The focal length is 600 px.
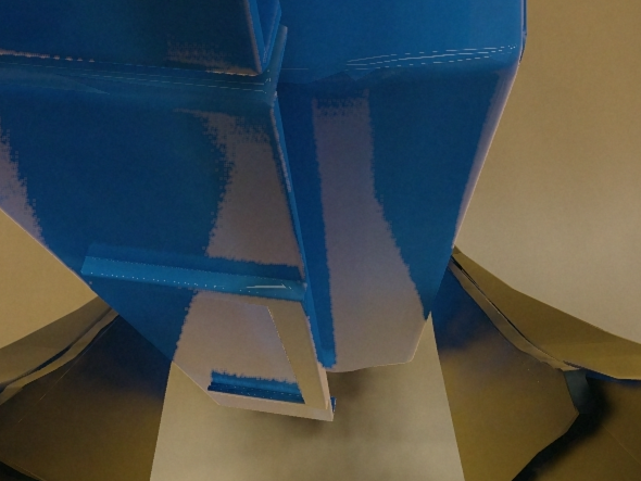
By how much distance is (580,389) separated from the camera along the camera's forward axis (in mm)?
66

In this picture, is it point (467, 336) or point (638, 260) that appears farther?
point (638, 260)

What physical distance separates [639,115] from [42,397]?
0.823ft

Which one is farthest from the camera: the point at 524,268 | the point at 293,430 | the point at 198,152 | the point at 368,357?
the point at 524,268

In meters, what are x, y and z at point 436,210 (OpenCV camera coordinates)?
(0.017, -0.004, 0.088)

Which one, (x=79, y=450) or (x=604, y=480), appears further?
(x=79, y=450)

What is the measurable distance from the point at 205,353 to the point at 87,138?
3.01 inches

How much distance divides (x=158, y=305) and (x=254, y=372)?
4.2 centimetres

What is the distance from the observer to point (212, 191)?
0.057m

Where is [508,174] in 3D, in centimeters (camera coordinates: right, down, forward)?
(7.4, -2.6, 23.7)

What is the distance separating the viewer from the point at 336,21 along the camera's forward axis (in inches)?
2.45

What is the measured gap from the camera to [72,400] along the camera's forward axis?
0.089 metres

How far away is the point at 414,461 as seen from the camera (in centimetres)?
19.2

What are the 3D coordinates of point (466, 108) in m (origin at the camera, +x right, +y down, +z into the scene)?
(0.016, -0.015, 0.067)

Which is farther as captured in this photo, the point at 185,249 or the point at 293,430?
the point at 293,430

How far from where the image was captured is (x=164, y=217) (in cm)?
6.4

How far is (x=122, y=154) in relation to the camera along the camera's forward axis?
5.3 cm

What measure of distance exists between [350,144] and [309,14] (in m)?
0.015

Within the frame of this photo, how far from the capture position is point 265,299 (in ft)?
0.249

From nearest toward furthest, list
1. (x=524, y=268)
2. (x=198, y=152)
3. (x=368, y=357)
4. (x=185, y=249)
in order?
(x=198, y=152) → (x=185, y=249) → (x=368, y=357) → (x=524, y=268)

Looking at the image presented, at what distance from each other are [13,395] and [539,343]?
6.9 centimetres

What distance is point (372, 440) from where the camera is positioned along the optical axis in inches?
7.65

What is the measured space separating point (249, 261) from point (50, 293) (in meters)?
0.169
